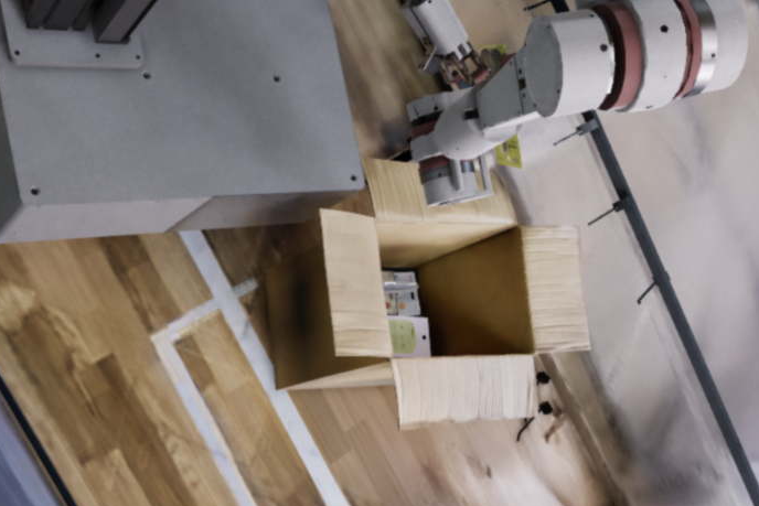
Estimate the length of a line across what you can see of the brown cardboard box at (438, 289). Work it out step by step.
Physical size ≈ 59.5 cm
Endpoints: (268, 304), (582, 277)
Apparent size = √((582 - 268)² + (304 - 277)²) = 315 px
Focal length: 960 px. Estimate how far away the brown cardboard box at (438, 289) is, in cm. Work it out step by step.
Depth = focal length · physical size / apparent size = 960 · 59.5 / 315 = 181.3 cm
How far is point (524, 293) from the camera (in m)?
1.75
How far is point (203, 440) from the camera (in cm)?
180.0
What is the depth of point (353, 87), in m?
2.10
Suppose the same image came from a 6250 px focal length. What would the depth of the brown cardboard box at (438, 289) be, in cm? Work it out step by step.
Depth = focal length · physical size / apparent size = 6250 · 59.5 / 315 = 1180.6 cm
